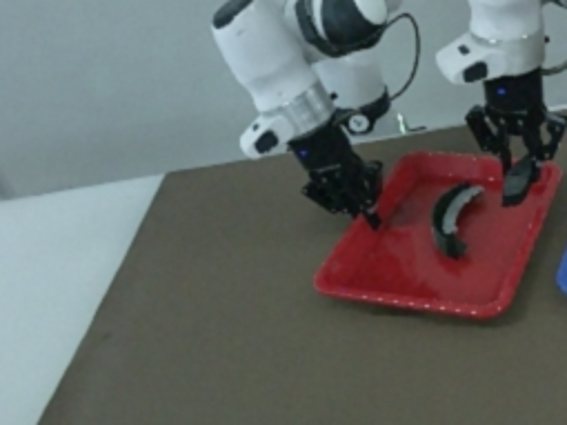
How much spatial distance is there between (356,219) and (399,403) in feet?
1.031

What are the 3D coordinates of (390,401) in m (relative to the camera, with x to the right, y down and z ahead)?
(0.117, 0.208, 0.823)

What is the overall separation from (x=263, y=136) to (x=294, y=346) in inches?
10.35

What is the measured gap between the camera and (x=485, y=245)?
979mm

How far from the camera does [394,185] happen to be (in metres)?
1.121

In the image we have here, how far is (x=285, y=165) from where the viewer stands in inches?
51.72

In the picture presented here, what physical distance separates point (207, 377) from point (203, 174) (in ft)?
1.625

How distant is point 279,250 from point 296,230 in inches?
1.86

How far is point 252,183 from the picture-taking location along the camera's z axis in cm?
129.7

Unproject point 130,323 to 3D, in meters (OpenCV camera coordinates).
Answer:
(-0.188, 0.145, 1.083)

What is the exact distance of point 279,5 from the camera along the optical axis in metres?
0.988

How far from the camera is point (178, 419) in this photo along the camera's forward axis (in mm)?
908

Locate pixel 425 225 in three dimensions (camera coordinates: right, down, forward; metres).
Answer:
(0.201, 0.021, 1.052)

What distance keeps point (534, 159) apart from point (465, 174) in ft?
0.701

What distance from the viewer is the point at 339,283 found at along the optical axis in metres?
0.997

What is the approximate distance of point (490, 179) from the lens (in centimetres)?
110.1

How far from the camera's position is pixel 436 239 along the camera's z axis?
989 mm
